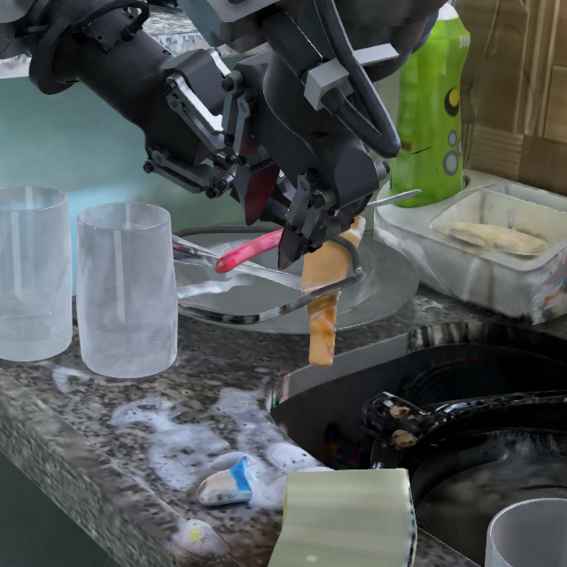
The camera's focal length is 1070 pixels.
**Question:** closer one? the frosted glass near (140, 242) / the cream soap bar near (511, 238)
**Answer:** That would be the frosted glass.

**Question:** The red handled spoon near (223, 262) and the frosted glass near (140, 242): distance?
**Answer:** It comes to 0.148m.

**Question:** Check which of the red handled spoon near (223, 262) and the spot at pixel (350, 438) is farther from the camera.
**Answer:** The farther one is the spot at pixel (350, 438).

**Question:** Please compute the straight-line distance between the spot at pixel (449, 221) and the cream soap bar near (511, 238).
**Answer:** roughly 0.078m

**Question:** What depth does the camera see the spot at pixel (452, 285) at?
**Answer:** Maybe 0.931m.

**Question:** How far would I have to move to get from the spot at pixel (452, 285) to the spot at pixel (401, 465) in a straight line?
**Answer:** About 0.218m.

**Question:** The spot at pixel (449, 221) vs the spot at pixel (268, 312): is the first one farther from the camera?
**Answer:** yes

